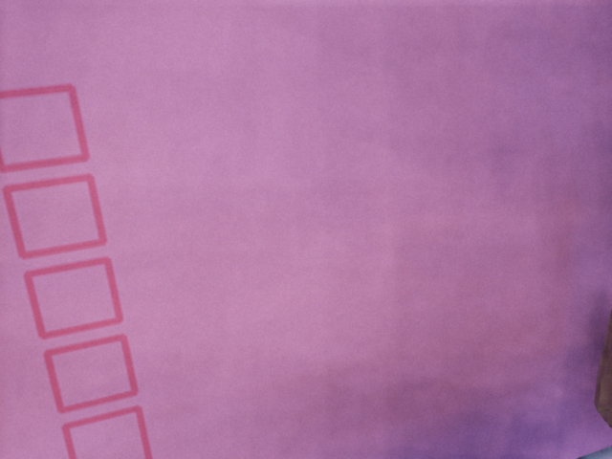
> What's farther from the viewpoint: the spot at (196, 282) or the spot at (586, 328)?
1) the spot at (586, 328)
2) the spot at (196, 282)
1
> How much distance separates the camera from the spot at (474, 340)?
1) 540 mm
2) 149 mm
3) 78 mm
4) 284 mm
3
> Estimate how far from the lens the spot at (57, 284) is.
1) 60 mm
2) 43 mm
3) 30 mm
4) 22 mm
1
> How far off is the spot at (586, 328) from the spot at (474, 340)? [millimetres]
19 mm
